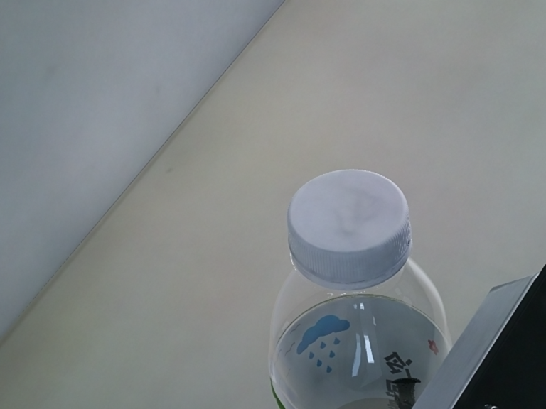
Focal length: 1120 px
**Distance from camera: which is greater, the surface at column 78, row 217 or the white bottle cap near column 347, row 230? Reply in plain English.**
The surface at column 78, row 217, by depth.

**How far from the camera would you say the surface at column 13, row 229 is (mm)? Reply in plain English.**
About 617 mm from the camera.

**which one is more distant the surface at column 414, row 6 or the surface at column 34, row 255
Reply in plain English.**
The surface at column 414, row 6 sits farther back.

**How far off is the white bottle cap near column 347, row 230 from the surface at column 34, row 255 (mm)? Reply in plain English.**
328 mm or so.

**Depth to the surface at column 70, row 152, please. Use mm. Reply in plain English.**
Around 641 mm.

